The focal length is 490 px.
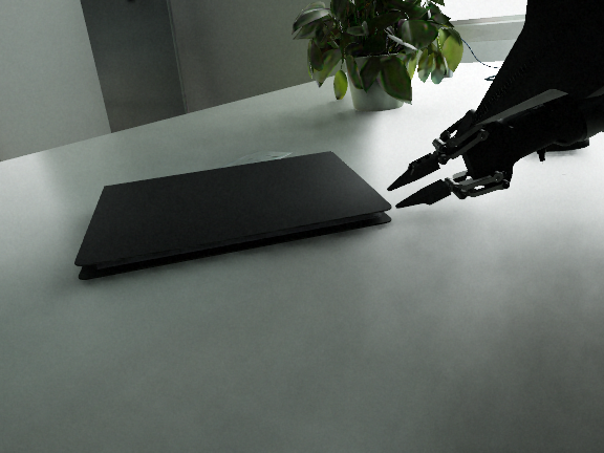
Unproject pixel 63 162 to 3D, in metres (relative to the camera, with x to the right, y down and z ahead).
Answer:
(-0.474, -0.128, 0.974)

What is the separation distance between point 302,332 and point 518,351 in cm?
14.5

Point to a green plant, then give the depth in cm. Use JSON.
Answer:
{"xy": [366, 31], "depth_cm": 105.9}

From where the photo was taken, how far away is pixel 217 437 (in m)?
0.268

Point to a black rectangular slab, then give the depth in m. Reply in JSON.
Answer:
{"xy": [113, 238], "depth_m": 0.506}

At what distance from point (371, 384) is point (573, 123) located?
35.4 cm

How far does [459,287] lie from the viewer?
0.387 metres

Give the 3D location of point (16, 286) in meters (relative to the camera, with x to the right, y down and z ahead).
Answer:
(-0.274, 0.058, 0.470)

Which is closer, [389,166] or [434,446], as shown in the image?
[434,446]

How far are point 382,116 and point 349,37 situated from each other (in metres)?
0.200

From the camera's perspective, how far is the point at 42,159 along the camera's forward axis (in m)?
1.013

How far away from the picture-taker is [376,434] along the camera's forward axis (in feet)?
0.849

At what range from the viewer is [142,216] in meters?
0.553

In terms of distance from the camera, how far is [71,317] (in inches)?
15.98

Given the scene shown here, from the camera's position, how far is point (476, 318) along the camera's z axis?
13.64 inches

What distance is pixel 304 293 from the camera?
0.404m

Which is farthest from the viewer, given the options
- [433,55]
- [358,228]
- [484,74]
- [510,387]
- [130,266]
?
[484,74]

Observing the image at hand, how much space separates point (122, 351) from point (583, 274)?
0.361 meters

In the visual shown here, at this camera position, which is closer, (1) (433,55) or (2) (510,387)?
(2) (510,387)
